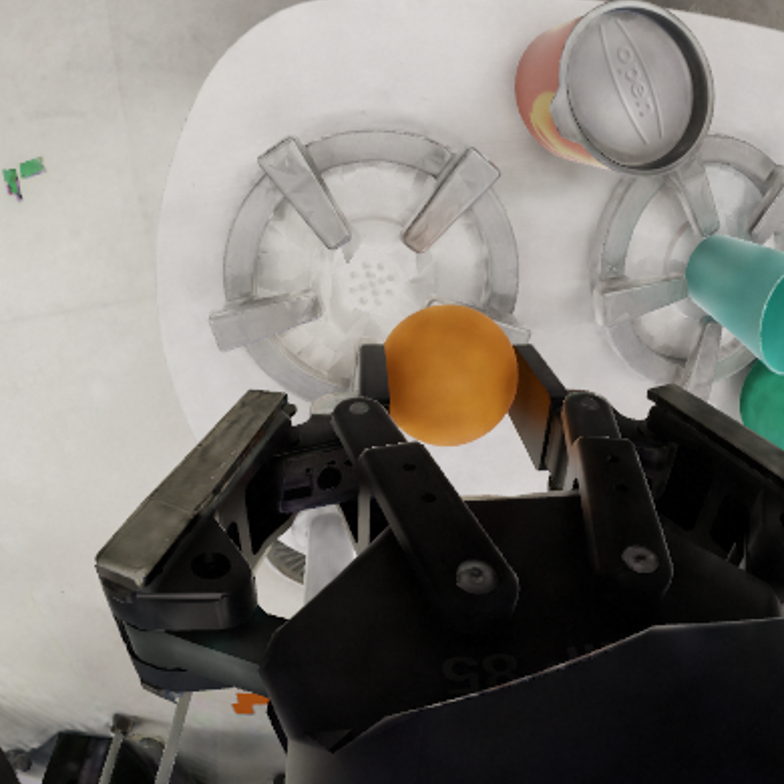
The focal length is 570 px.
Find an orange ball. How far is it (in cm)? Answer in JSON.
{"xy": [457, 386], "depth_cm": 14.7}
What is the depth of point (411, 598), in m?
0.076
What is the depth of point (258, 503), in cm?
12.5
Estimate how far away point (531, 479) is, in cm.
29.6
